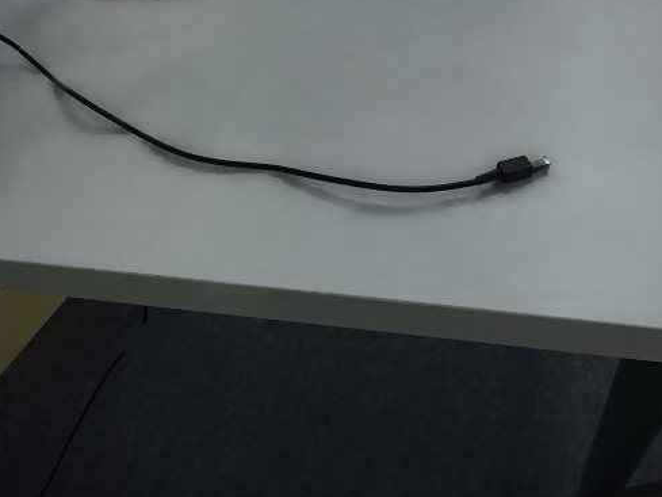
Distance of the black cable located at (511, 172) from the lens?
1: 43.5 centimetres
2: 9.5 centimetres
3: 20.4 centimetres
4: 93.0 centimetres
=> 1: 43.5 centimetres
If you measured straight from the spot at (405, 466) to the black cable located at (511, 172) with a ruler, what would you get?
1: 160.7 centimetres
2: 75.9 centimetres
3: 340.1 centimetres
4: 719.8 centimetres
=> 2: 75.9 centimetres
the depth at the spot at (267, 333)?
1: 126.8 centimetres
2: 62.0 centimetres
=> 1: 126.8 centimetres
